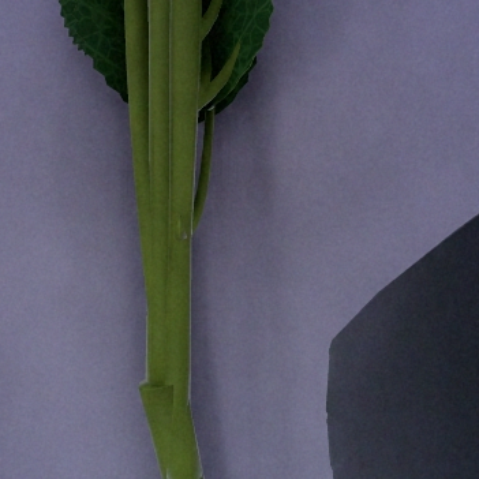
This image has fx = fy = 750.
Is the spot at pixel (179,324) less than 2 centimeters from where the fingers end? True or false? false
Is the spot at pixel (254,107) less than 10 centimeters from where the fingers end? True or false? true
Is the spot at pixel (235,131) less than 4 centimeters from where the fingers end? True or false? false
